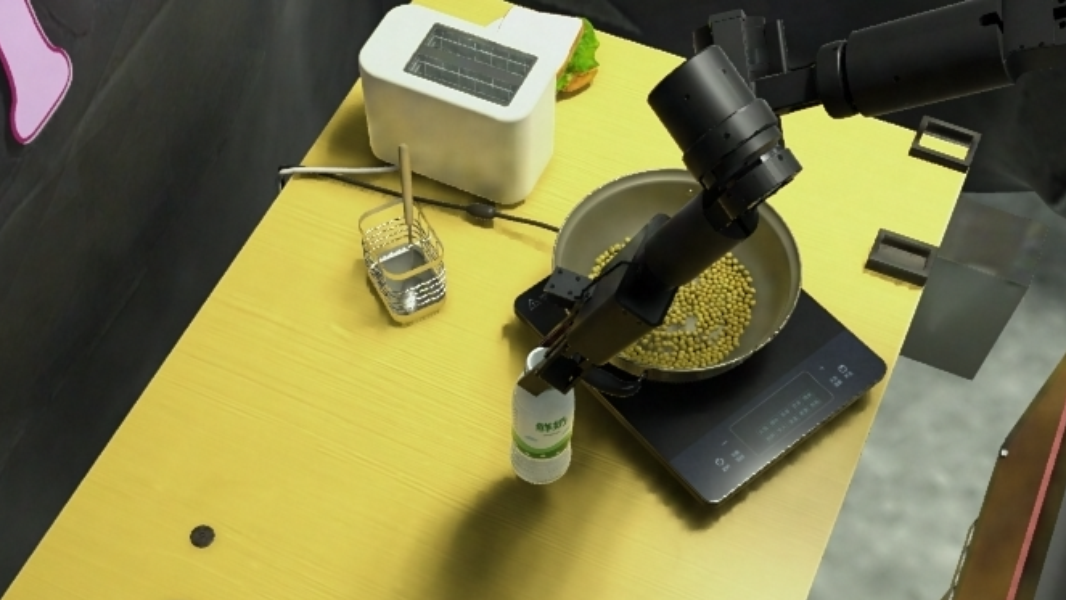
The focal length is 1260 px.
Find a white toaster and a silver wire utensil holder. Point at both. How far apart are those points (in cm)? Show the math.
White toaster: pixel (423, 89), depth ≈ 144.5 cm
Silver wire utensil holder: pixel (396, 258), depth ≈ 152.5 cm
Gap across the image ≈ 18.4 cm
Depth gap = 152.5 − 144.5 = 8.0 cm
Distance = √(gap across the image² + depth gap²) = √(18.4² + 8.0²) = 20.1 cm
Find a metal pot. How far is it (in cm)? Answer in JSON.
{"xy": [777, 283], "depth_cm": 139.7}
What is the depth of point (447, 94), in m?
1.440
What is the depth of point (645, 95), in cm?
164.5
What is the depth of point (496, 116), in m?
1.425
